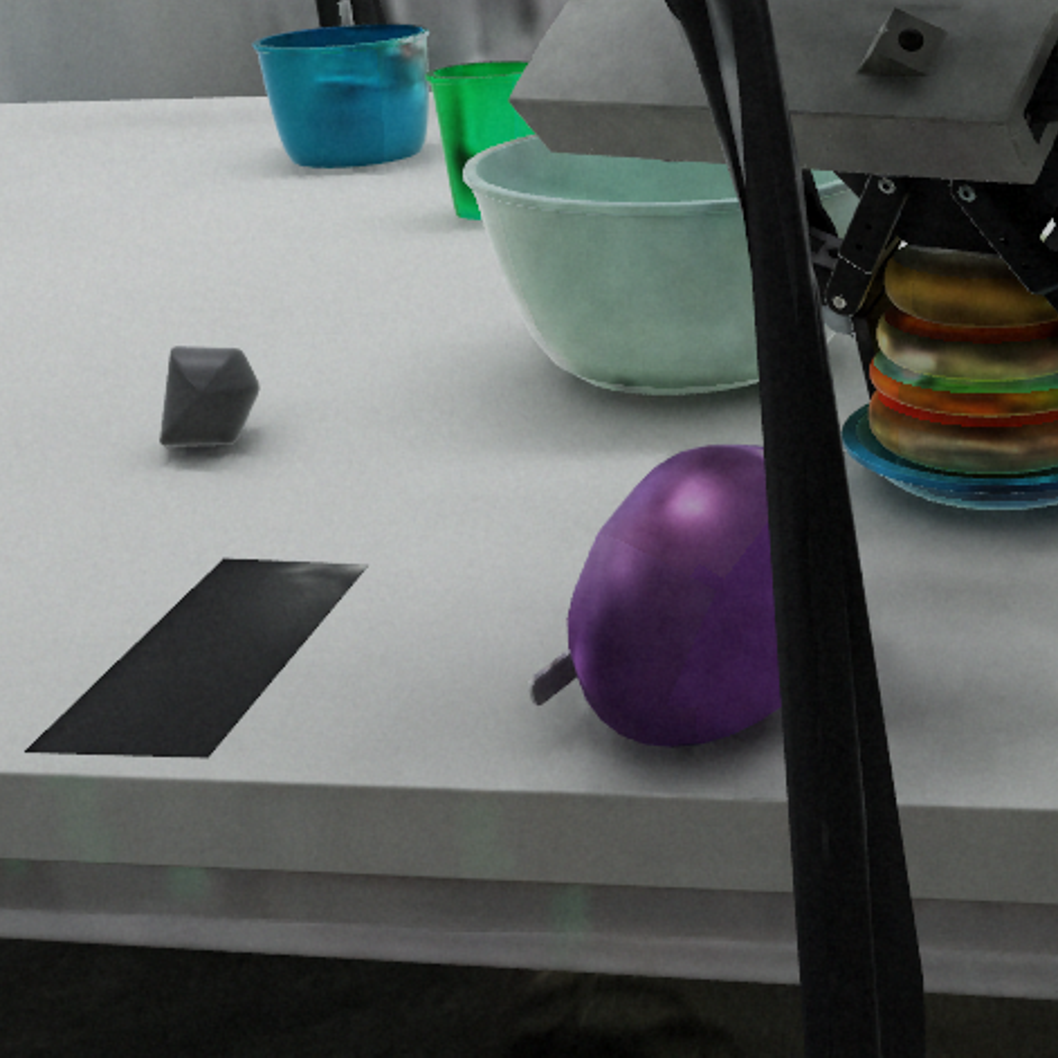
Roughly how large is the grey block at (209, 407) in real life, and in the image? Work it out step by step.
Actual size ≈ 3.3 cm
Opposite edges: (207, 444), (214, 348)
Size in pixels = √((214 − 207)² + (444 − 348)²) = 96 px
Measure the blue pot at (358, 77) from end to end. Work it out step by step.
Actual size ≈ 9.7 cm
Opposite edges: (267, 96), (429, 96)
Size in pixels = 429 − 267 = 162 px
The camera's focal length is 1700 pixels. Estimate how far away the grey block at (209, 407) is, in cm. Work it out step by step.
Depth = focal length × actual size ÷ size in pixels = 1700 × 3.3 ÷ 96 = 58.4 cm
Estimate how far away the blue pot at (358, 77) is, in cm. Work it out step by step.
Depth = focal length × actual size ÷ size in pixels = 1700 × 9.7 ÷ 162 = 101.8 cm
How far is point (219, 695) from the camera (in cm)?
42.8
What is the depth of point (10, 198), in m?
1.020
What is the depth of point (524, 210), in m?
0.586
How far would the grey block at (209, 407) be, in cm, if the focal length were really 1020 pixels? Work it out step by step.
Depth = focal length × actual size ÷ size in pixels = 1020 × 3.3 ÷ 96 = 35.1 cm
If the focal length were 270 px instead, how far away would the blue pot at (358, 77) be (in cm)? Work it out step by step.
Depth = focal length × actual size ÷ size in pixels = 270 × 9.7 ÷ 162 = 16.2 cm
